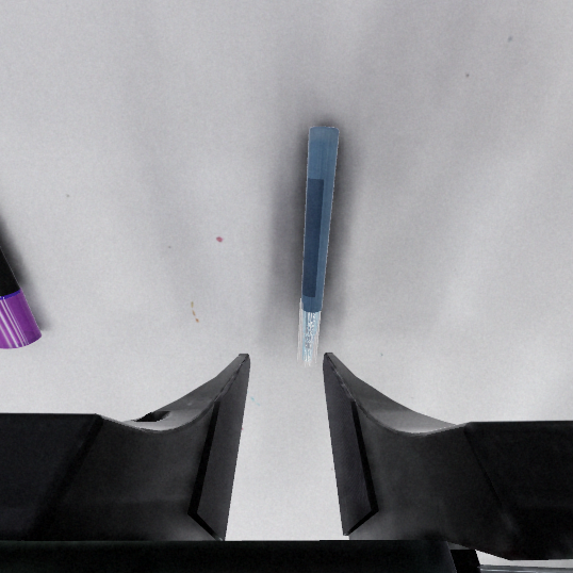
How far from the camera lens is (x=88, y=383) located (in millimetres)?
185

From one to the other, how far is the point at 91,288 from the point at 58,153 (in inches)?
2.51

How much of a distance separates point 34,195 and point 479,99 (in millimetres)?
193

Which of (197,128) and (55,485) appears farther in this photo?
(197,128)

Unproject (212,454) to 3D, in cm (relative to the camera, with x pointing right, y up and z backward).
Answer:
(-2.0, -4.8, -7.6)

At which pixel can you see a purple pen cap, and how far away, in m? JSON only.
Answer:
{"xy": [11, 313], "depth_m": 0.147}

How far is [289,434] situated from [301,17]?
0.728ft

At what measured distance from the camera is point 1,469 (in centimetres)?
3.0

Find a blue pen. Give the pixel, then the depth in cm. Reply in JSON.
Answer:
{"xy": [327, 150], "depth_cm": 10.9}

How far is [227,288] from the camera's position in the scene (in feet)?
0.489

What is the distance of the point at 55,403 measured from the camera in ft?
0.638

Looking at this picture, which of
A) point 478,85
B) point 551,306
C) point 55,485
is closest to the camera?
point 55,485

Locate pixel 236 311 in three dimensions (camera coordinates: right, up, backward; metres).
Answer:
(-0.026, -0.015, -0.155)

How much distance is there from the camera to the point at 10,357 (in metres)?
0.179

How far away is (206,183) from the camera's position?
0.128 meters

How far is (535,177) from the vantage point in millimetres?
118

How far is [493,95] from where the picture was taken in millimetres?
107

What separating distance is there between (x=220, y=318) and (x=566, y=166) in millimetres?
174

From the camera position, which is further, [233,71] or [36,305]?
[36,305]
